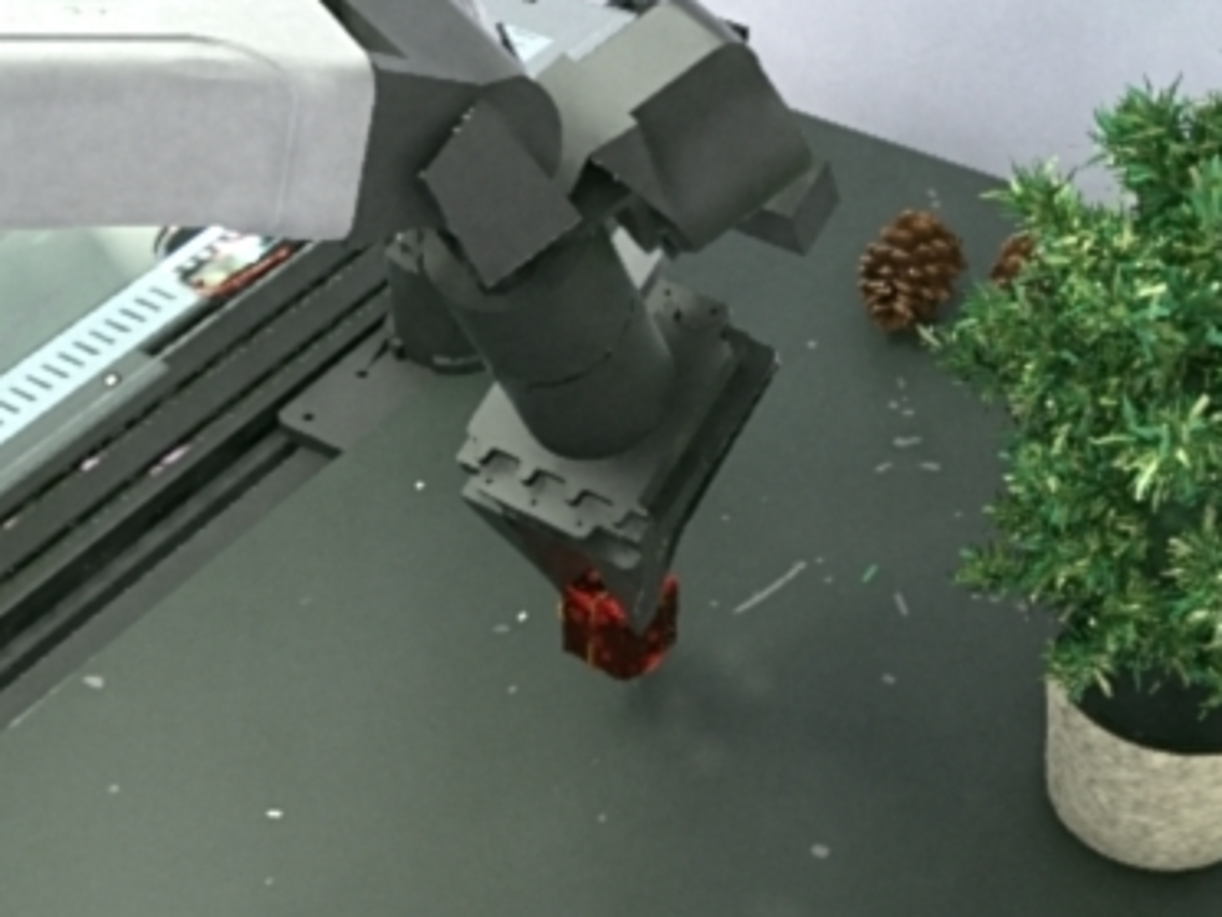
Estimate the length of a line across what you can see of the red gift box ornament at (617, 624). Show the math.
Actual size ≈ 4.7 cm
Edges: (558, 617), (676, 632)
Apparent size = √((676 − 558)² + (632 − 617)²) = 119 px
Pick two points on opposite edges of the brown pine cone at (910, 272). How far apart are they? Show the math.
Actual size ≈ 5.5 cm
Edges: (877, 320), (945, 224)
Apparent size = √((945 − 877)² + (320 − 224)²) = 118 px
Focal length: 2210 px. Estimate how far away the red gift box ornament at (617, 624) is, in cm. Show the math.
Distance = focal length × actual size / apparent size = 2210 × 4.7 / 119 = 87.3 cm
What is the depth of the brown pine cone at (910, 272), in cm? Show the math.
Distance = focal length × actual size / apparent size = 2210 × 5.5 / 118 = 103.0 cm
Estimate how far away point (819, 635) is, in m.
0.918
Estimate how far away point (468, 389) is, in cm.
105.7
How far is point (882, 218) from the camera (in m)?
1.137
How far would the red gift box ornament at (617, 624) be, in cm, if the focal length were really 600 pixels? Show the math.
Distance = focal length × actual size / apparent size = 600 × 4.7 / 119 = 23.7 cm
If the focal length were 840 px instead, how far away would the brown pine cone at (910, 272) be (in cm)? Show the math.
Distance = focal length × actual size / apparent size = 840 × 5.5 / 118 = 39.2 cm
